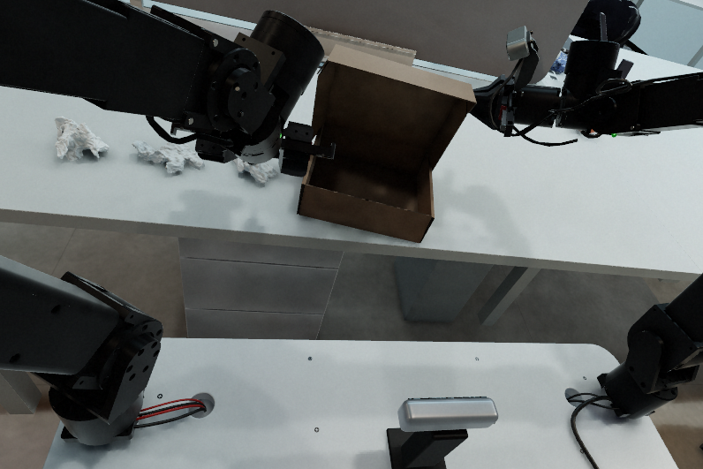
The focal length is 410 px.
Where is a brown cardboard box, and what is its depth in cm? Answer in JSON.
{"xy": [391, 139], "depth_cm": 75.0}
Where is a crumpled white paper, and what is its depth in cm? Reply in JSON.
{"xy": [76, 138], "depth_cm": 59.4}
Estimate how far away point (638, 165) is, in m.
1.102
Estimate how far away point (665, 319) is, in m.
0.464
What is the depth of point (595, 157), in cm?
106.6
